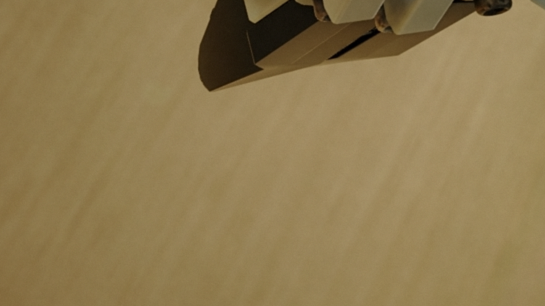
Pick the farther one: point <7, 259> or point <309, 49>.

point <7, 259>

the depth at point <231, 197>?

0.491 m

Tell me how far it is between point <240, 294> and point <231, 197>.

0.022 m

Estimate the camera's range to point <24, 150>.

0.484 m

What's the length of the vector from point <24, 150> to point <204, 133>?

0.036 m

